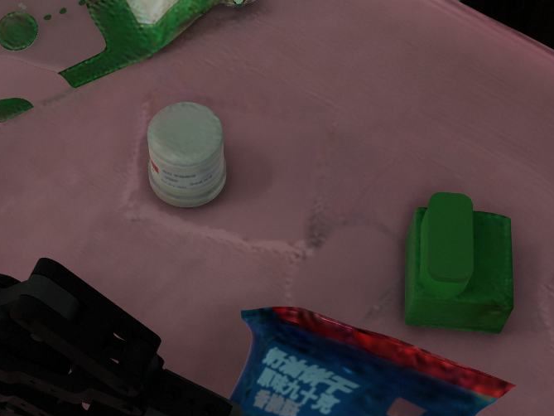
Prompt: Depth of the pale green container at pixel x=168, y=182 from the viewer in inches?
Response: 26.7 in

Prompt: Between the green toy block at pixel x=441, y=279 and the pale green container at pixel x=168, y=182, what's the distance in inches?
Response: 7.5 in

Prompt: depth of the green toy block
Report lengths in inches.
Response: 23.7 in

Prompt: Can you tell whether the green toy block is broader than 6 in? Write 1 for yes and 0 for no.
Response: 0

